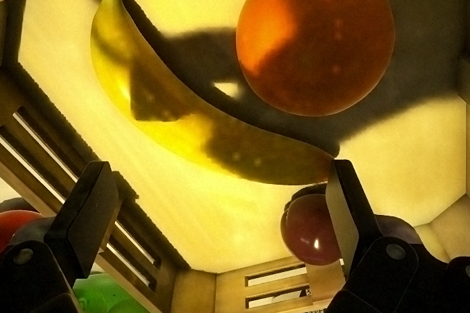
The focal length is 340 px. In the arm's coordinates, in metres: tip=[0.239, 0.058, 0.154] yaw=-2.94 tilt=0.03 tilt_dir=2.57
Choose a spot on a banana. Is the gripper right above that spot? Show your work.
Banana: at (262, 155)
Spot straight below the gripper: (226, 76)
Error right in the picture ≈ 0.022 m
Error up in the picture ≈ -0.036 m
Picture right, in the arm's axes = (cos(yaw), sin(yaw)) = (cos(-2.94), sin(-2.94)) = (-0.980, -0.200)
Picture up, in the arm's axes = (-sin(yaw), cos(yaw)) = (0.200, -0.980)
Move = error right * picture right + error up * picture up = 0.022 * (-0.980, -0.200) + (-0.036) * (0.200, -0.980) = (-0.029, 0.031) m
Target = tip + move = (0.239, 0.058) + (-0.029, 0.031) = (0.210, 0.089) m
Length of the move = sqrt((-0.029)^2 + 0.031^2) = 0.042 m
Lined up (within 0.02 m)? 0.042 >= 0.02, so no
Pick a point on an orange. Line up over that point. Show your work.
Orange: at (291, 29)
Spot straight below the gripper: (226, 76)
Error right in the picture ≈ 0.027 m
Error up in the picture ≈ 0.052 m
Picture right, in the arm's axes = (cos(yaw), sin(yaw)) = (cos(-2.94), sin(-2.94)) = (-0.980, -0.200)
Picture up, in the arm's axes = (-sin(yaw), cos(yaw)) = (0.200, -0.980)
Move = error right * picture right + error up * picture up = 0.027 * (-0.980, -0.200) + 0.052 * (0.200, -0.980) = (-0.016, -0.056) m
Target = tip + move = (0.239, 0.058) + (-0.016, -0.056) = (0.223, 0.002) m
Length of the move = sqrt((-0.016)^2 + (-0.056)^2) = 0.058 m
Lined up to begin with (within 0.02 m)? 0.058 >= 0.02, so no
